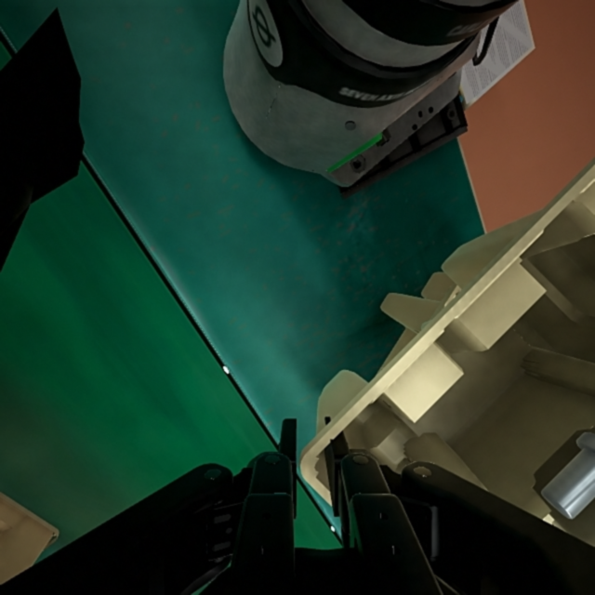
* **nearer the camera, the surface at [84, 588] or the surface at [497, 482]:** The surface at [84, 588]
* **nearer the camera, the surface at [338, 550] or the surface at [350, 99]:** The surface at [338, 550]
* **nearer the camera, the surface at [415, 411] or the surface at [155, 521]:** The surface at [155, 521]
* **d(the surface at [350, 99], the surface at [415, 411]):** 16.3cm
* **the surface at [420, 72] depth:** 14.1cm
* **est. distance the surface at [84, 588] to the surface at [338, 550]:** 5.1cm
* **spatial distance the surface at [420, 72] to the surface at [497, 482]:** 21.2cm
